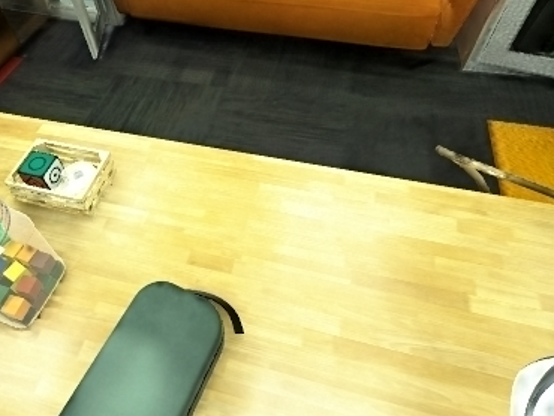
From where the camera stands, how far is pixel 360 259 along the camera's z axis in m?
0.693

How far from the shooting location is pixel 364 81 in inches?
79.99

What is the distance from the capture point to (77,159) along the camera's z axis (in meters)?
0.778

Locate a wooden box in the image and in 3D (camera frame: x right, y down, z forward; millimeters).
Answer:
(92,201), at (-333, -13, 694)

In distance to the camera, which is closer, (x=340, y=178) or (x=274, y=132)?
(x=340, y=178)

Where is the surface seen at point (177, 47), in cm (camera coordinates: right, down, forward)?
(-56.9, -91.5, 215.3)

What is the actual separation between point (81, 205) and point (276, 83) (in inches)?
59.45

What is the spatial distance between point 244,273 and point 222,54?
69.17 inches

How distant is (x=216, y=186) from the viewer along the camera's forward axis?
75.8cm

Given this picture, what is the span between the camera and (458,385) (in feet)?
1.977

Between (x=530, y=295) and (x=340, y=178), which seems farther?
(x=340, y=178)

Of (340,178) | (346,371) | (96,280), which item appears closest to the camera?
(346,371)

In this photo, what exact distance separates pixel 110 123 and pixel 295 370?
1.590 meters

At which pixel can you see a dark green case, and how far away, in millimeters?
[160,328], 534 millimeters

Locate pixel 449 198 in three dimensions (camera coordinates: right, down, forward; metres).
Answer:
(0.302, -0.023, 0.768)

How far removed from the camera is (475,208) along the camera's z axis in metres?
0.759

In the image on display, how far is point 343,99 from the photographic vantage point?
76.92 inches

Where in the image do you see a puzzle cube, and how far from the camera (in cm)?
[48, 168], 69.4 cm

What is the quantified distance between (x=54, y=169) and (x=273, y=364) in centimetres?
51.1

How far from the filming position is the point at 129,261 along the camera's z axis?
66.7 cm
